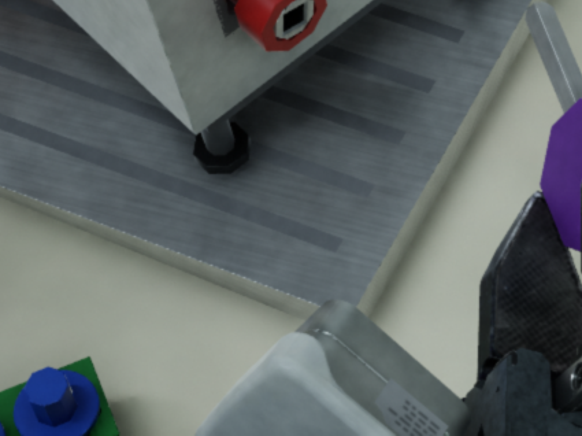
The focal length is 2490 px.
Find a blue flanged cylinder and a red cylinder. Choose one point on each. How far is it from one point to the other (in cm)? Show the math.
Blue flanged cylinder: at (59, 399), depth ≈ 65.9 cm
Red cylinder: at (288, 3), depth ≈ 67.2 cm
Difference across the image ≈ 12.0 cm
Depth difference = 67.2 − 65.9 = 1.3 cm
Total distance = √(difference across the image² + depth difference²) = √(12.0² + 1.3²) = 12.1 cm
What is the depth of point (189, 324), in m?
0.720
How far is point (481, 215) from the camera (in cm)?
74.0
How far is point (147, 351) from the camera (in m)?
0.715
